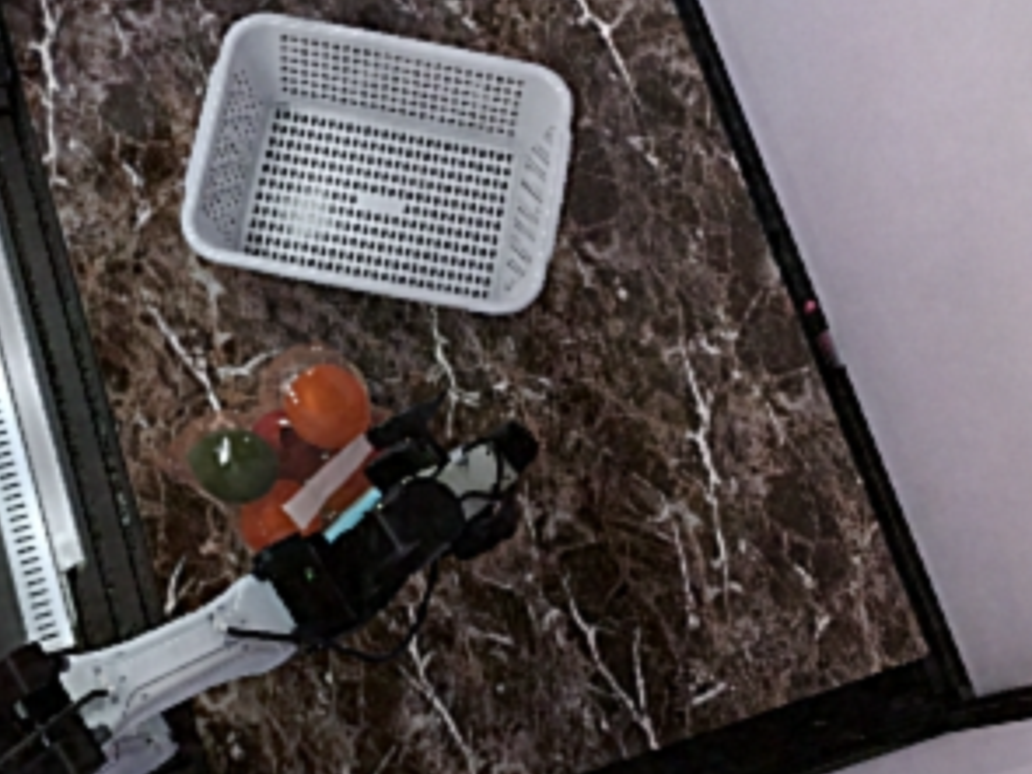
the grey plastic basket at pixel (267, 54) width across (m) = 0.4
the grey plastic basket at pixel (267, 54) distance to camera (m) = 1.4
